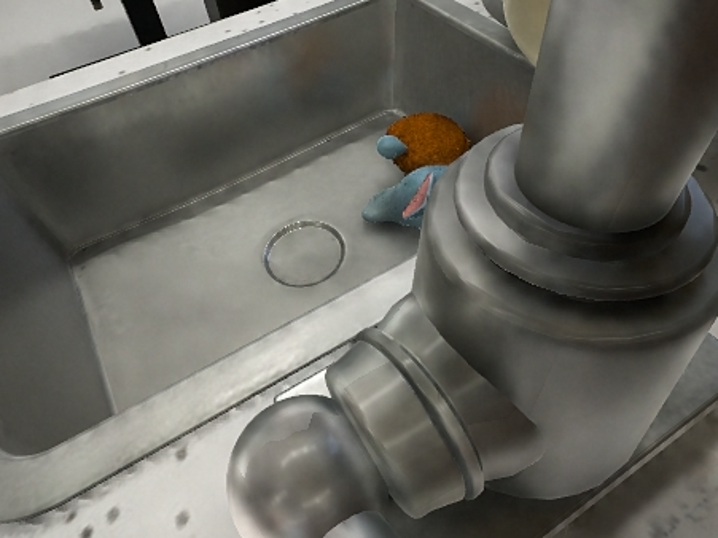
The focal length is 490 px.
> What is the direct line distance between pixel column 158, row 164 and the tap lever located at column 301, row 484?
A. 60mm
B. 228mm
C. 93mm
D. 146mm
B
> So how far away from us is the tap lever located at column 301, row 484 in this picture?
A. 110mm
B. 63mm
C. 193mm
D. 36mm
B
> Give the depth of pixel column 94, row 188 relative to the camera.
A. 471mm
B. 243mm
B
> Which sits in front relative to the camera, pixel column 158, row 164 or pixel column 339, row 113?
A. pixel column 339, row 113
B. pixel column 158, row 164
B
> Using depth, how far is pixel column 473, row 194 from pixel column 339, row 113?
A. 247mm
B. 554mm
C. 830mm
D. 370mm
A
> Is pixel column 473, row 194 in excess of 30mm from the lens?
A. No
B. Yes
B
> Please report the distance between the lens and pixel column 470, row 385.
A. 32mm
B. 68mm
B
> what is the distance from camera to pixel column 303, row 31 minus the distance to pixel column 694, row 514
A. 146mm
B. 47mm
C. 82mm
A
